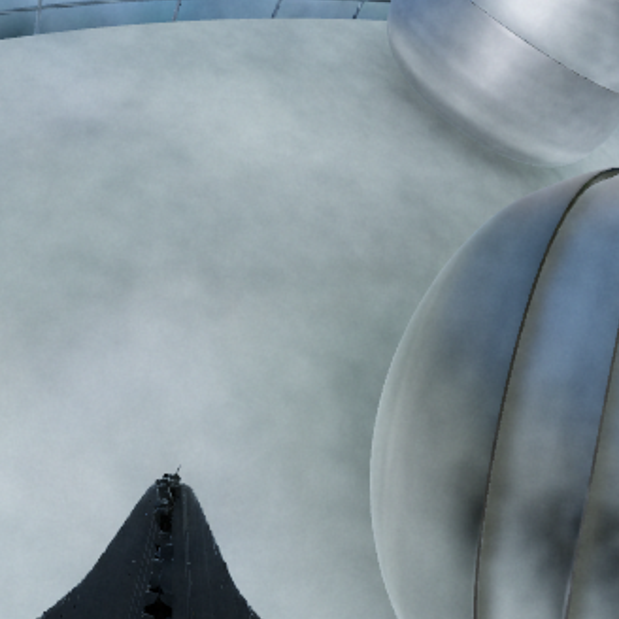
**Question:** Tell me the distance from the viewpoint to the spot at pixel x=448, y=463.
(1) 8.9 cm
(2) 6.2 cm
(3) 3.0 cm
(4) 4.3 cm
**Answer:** 1

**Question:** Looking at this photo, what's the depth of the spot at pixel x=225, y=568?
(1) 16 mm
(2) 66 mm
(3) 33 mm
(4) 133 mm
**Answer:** 2

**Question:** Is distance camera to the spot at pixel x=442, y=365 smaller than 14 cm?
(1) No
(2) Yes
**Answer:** 2

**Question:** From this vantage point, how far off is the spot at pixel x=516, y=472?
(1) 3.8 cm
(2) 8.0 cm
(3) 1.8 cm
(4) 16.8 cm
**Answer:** 2

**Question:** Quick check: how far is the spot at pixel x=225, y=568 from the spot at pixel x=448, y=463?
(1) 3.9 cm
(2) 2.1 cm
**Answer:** 1

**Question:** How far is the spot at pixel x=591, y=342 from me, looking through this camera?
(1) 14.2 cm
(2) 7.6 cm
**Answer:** 2

